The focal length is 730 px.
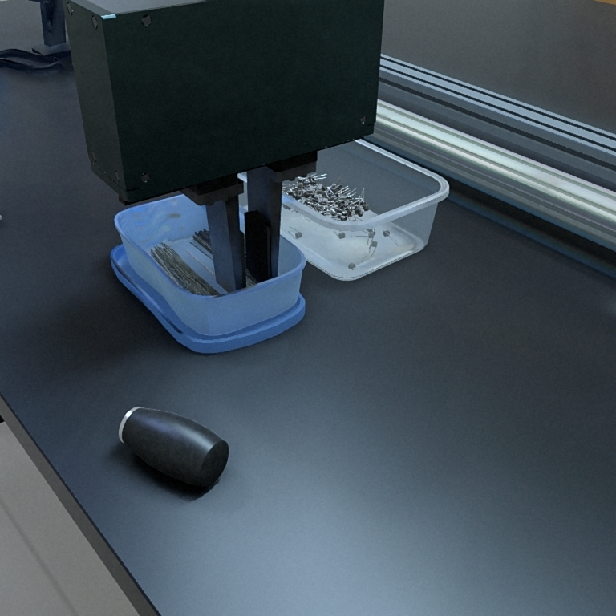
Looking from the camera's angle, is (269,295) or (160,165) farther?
(269,295)

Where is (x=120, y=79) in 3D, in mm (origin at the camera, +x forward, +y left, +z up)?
(308, 79, 96)

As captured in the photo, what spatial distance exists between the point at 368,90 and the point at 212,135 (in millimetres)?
97

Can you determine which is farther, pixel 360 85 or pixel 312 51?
pixel 360 85

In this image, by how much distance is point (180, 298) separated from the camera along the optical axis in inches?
16.11

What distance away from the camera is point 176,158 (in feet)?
1.124

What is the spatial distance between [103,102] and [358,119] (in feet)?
0.464

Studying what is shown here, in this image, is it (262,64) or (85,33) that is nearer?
(85,33)

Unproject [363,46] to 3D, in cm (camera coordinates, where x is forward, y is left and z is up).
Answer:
(37.7, -2.9, 13.5)

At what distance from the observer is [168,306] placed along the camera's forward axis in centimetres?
44.3

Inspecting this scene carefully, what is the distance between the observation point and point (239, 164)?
36.6cm

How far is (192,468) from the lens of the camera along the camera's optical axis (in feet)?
1.035

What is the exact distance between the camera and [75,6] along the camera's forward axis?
30.9cm

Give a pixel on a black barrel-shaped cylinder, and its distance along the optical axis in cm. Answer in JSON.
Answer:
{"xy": [193, 461], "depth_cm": 31.5}

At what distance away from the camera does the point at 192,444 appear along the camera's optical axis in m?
0.317

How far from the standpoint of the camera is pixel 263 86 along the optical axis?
0.352 metres

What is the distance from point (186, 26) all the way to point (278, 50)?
51mm

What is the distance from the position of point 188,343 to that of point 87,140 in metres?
0.122
